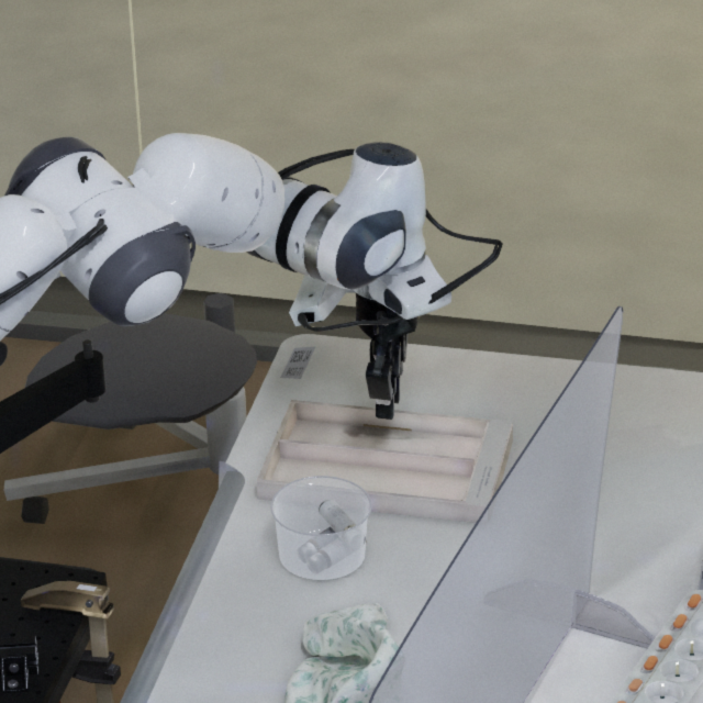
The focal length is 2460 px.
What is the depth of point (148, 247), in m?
2.38
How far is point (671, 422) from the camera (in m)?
3.05
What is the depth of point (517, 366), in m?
3.18
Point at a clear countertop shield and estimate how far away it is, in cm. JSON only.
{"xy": [486, 643], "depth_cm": 238.9}
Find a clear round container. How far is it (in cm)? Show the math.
Pixel: (304, 500)
Endpoints: (275, 527), (366, 527)
Size in pixels = 366 - 275 = 91 px
Actual size ≈ 10.4 cm
Distance from the camera = focal length · actual size / size in pixels = 2460 · 10.4 / 91 = 281.1 cm
